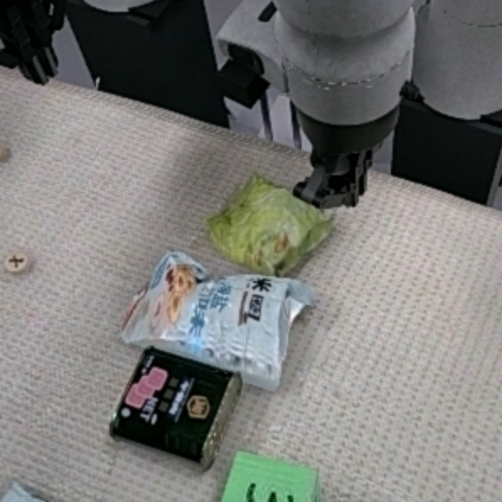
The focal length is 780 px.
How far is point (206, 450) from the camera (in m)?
0.699
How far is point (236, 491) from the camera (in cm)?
64.6
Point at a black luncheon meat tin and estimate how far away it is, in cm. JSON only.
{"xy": [191, 400], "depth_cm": 71.1}
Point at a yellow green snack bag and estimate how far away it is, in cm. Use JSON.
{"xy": [240, 233], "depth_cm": 84.9}
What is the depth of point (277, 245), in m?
0.829
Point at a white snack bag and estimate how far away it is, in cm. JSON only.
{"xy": [201, 327], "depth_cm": 76.0}
